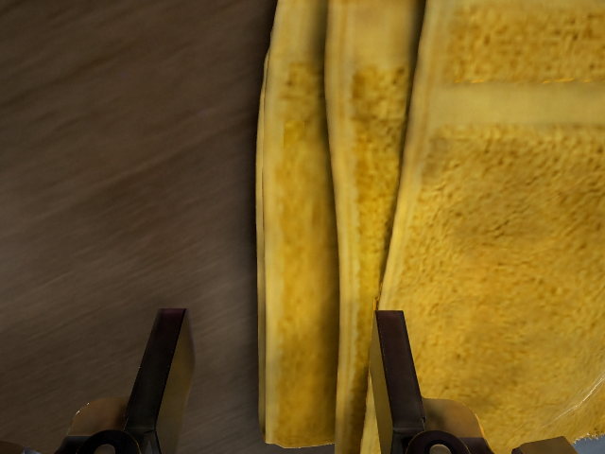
[request] Give me the range from the camera to the spot at (480, 235). (Unit: mm) Leave out the unit.
[reply] 152
[request] How far from the camera would you say the spot at (409, 183) is, in mm? Leave out the unit.
[reply] 138
[request] In this photo, does the spot at (206, 157) lie less than 300 mm from the point the shot was taken from?
[reply] yep
[request] Compared with the spot at (504, 154), is the spot at (468, 340) closer to the camera?
[reply] nope
[request] The spot at (479, 290) — depth, in mm? Leave out the unit.
[reply] 165
